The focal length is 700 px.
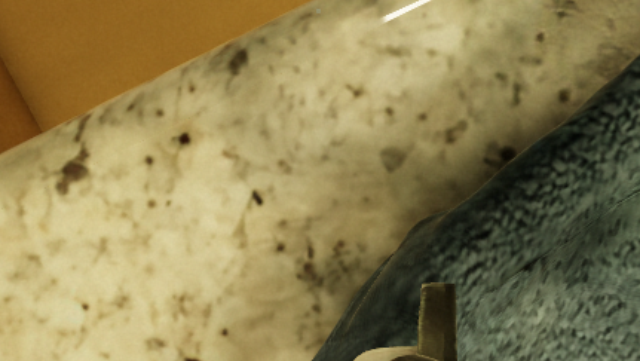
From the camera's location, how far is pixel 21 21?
15.38 inches

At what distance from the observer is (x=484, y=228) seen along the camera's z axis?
0.164m

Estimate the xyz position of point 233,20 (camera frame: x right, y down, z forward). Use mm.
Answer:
(-42, -83, 366)

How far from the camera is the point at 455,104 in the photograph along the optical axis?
0.186 meters

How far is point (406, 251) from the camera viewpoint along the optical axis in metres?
0.180

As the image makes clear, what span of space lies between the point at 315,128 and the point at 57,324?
0.098 metres

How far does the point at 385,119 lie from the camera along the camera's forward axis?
0.191m

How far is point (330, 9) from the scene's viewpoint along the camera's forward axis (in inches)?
7.53

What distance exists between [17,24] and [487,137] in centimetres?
29.5

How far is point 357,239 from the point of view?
201mm

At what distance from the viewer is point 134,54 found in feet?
1.253

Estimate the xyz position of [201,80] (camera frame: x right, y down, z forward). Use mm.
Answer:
(-32, -28, 202)

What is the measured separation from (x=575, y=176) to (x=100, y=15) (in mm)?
293

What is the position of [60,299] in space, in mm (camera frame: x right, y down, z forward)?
(-73, 34, 224)

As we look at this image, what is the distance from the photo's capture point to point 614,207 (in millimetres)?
162
